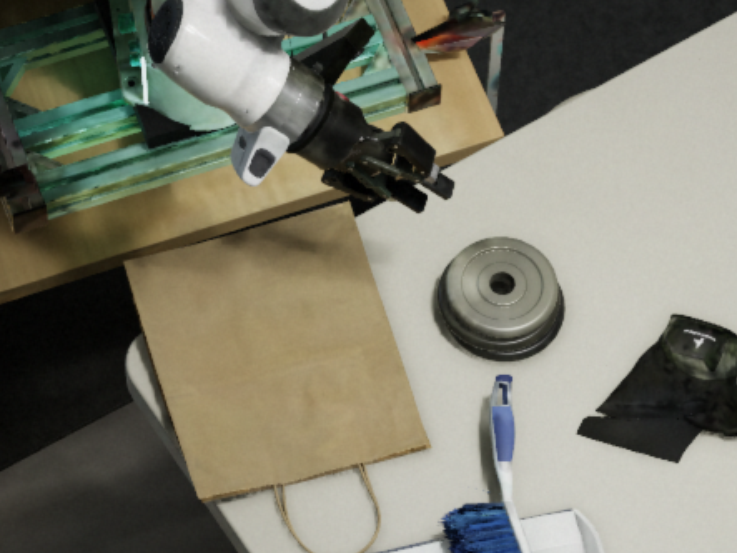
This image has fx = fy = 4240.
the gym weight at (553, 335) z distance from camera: 15 ft
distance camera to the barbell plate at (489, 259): 15 ft
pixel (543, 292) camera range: 15 ft
